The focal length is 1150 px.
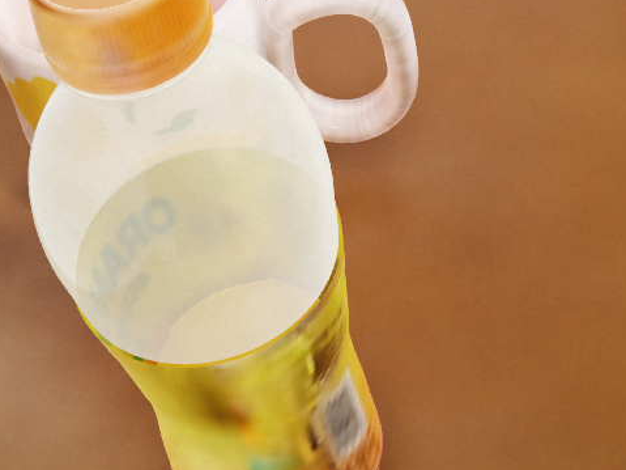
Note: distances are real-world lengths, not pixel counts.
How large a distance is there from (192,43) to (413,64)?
20.2cm

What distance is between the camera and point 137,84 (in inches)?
8.11

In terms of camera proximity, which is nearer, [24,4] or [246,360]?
[246,360]

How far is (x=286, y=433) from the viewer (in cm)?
29.0

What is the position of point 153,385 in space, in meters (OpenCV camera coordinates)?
(-0.037, 0.035, 0.269)

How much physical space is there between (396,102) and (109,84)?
0.22 meters

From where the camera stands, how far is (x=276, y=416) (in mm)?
281

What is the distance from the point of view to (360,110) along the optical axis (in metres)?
0.43

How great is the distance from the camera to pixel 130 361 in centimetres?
25.9

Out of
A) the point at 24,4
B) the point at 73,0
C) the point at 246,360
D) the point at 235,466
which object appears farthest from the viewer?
the point at 24,4

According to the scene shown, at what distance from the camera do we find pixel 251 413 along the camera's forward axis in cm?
27.5

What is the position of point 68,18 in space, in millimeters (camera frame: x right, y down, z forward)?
(-42, -37, 196)

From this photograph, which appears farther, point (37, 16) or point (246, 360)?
point (246, 360)

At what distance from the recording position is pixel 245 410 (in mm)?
273

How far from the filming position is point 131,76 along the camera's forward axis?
0.673 ft

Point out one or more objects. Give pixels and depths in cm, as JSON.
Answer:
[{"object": "drink bottle", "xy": [179, 245], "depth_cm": 22.3}]

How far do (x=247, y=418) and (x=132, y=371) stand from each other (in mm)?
31
